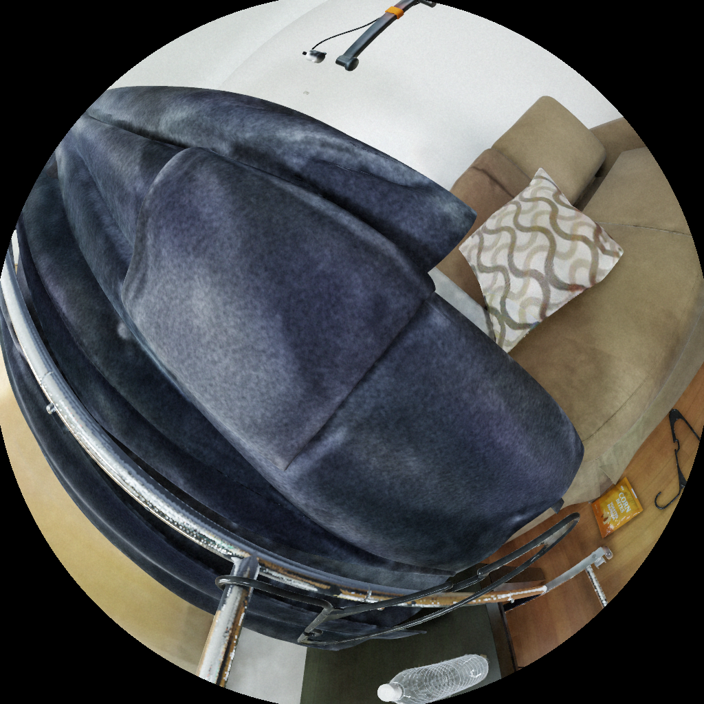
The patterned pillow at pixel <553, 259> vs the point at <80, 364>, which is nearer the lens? The point at <80, 364>.
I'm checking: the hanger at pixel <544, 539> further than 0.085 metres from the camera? Yep.
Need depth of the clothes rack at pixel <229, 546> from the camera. About 0.131 metres.
